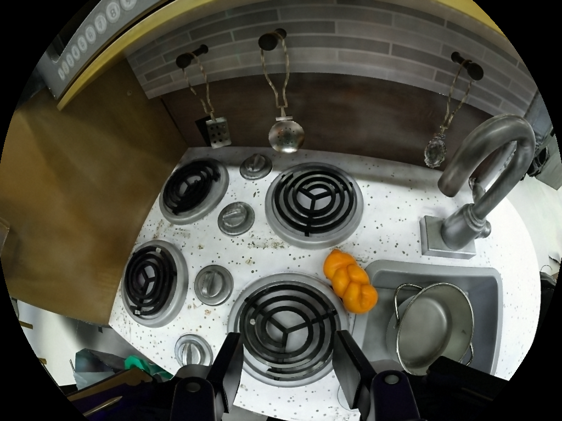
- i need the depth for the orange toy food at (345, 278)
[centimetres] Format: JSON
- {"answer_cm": 18.6}
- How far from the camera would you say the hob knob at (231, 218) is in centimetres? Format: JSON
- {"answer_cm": 25.6}
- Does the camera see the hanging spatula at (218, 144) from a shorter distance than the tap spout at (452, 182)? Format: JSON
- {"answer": false}
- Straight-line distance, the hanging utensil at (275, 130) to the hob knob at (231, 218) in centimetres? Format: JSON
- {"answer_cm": 12.8}
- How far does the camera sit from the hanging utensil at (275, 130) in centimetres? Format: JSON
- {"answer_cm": 22.5}
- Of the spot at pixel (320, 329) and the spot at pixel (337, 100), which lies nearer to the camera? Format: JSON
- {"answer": "spot at pixel (320, 329)"}
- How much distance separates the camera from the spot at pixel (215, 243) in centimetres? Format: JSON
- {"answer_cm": 25.3}
